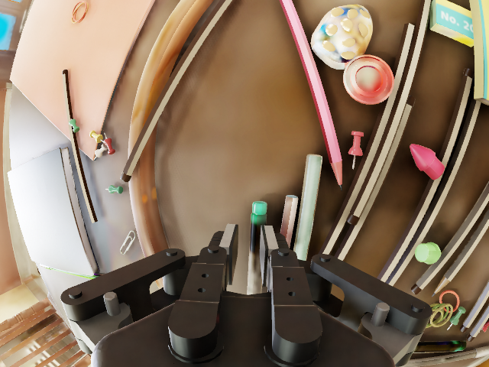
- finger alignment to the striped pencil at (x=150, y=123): left 65 millimetres and up 74 millimetres
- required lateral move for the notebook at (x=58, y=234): left
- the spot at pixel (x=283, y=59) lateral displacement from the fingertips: right 21 millimetres
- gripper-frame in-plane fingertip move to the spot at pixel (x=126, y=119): left 114 millimetres and up 83 millimetres
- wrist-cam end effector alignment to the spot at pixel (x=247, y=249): left 2 millimetres and down 15 millimetres
